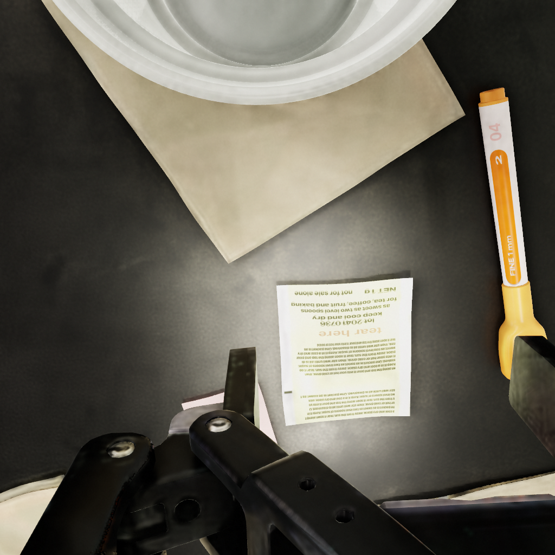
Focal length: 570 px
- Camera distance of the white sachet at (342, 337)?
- 23.9 centimeters
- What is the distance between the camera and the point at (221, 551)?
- 11.1 centimeters
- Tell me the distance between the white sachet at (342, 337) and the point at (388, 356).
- 2.2 centimeters
